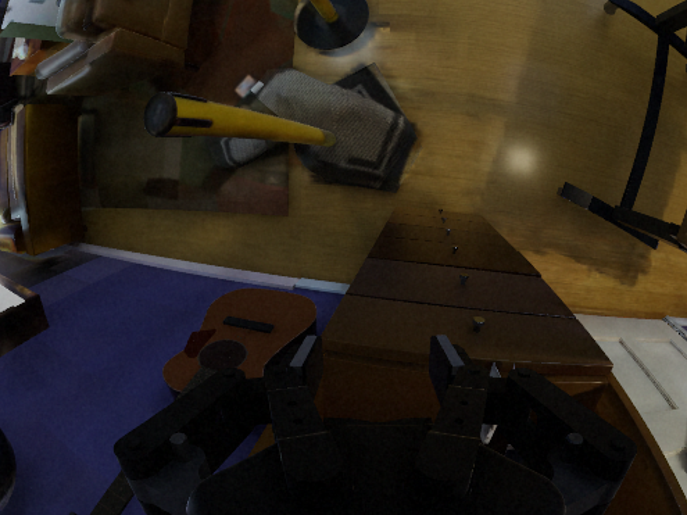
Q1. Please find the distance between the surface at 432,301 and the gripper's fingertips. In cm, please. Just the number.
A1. 30.5

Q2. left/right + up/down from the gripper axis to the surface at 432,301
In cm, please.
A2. 8.3 right, 5.0 down

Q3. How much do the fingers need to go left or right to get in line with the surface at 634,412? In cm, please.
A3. 28.0 right

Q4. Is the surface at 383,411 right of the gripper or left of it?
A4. right

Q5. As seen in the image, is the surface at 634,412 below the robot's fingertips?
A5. yes

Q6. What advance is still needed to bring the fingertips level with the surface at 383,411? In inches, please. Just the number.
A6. 6.8

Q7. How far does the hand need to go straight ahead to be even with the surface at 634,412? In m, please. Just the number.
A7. 0.067

